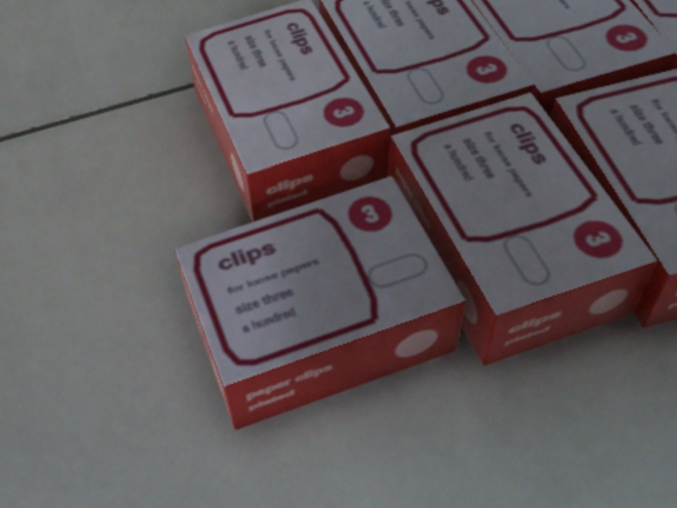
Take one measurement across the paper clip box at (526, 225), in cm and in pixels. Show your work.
Actual size: about 5.8 cm
Endpoints: (472, 110), (578, 333)
Size in the image = sqrt((578 - 472)^2 + (333 - 110)^2) = 247 px
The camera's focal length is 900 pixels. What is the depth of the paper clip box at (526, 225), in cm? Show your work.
Depth = focal length * actual size / size in the image = 900 * 5.8 / 247 = 21.1 cm
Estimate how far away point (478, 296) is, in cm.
19.3
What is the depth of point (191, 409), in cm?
20.6
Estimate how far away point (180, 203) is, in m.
0.243
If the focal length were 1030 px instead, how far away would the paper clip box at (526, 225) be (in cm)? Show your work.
Depth = focal length * actual size / size in the image = 1030 * 5.8 / 247 = 24.2 cm
